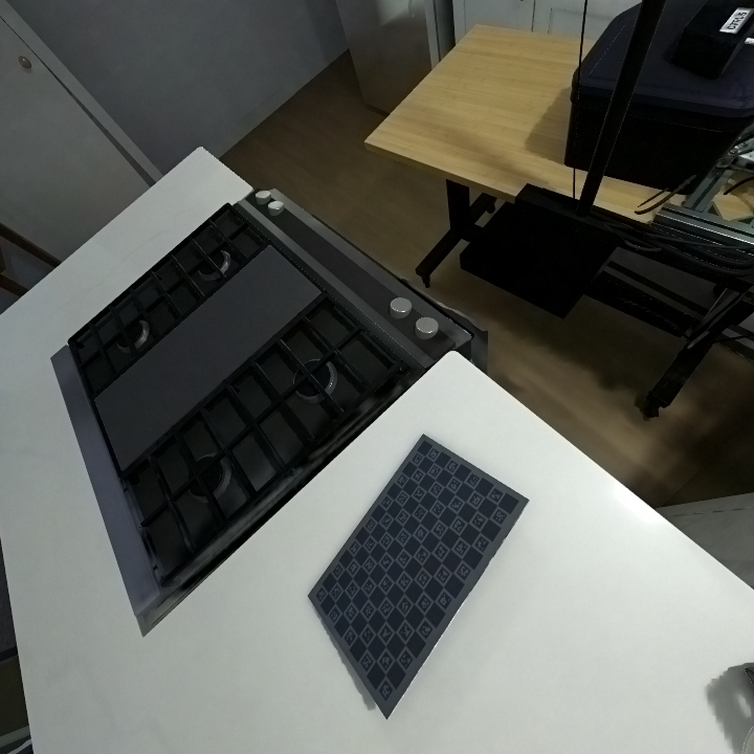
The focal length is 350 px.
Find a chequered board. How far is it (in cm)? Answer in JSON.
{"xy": [389, 613], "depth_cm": 45.3}
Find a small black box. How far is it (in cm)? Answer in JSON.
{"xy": [734, 14], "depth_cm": 62.0}
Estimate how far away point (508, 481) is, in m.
0.51
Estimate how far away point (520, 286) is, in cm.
138.9
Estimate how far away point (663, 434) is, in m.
1.27
